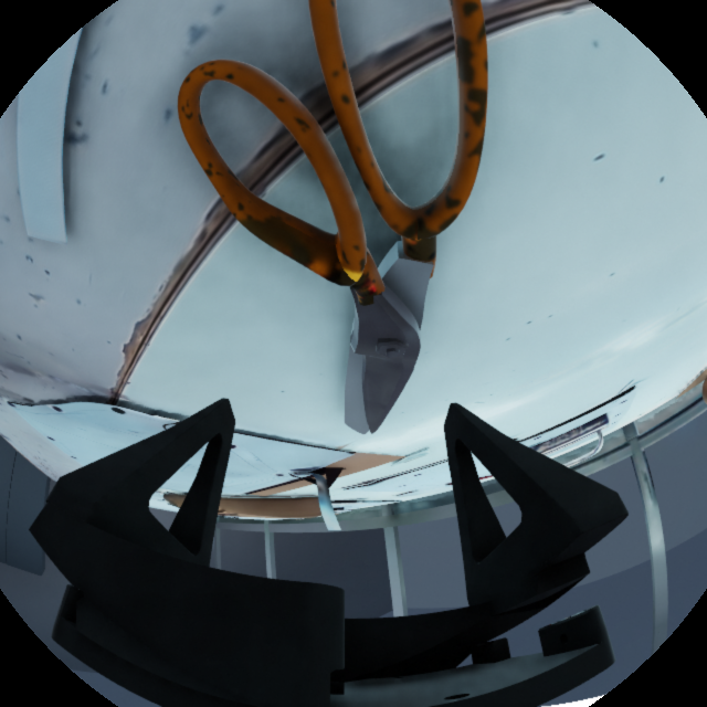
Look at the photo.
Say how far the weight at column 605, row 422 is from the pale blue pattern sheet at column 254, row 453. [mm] Around 591 millimeters, point to point.
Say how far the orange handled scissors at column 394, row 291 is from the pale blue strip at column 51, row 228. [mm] Around 146 millimeters, point to point.
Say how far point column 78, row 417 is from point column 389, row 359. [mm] Around 332 millimeters, point to point.
